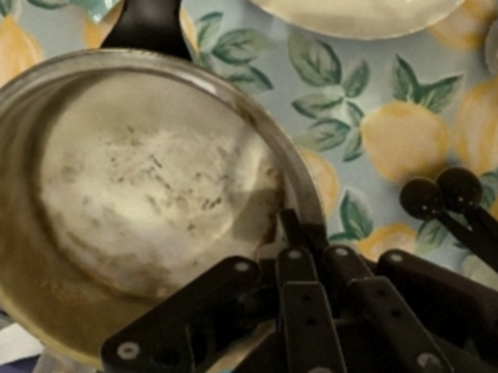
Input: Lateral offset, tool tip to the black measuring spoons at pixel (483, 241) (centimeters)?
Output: 17.0 cm to the right.
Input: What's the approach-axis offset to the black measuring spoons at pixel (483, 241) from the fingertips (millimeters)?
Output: ~61 mm.
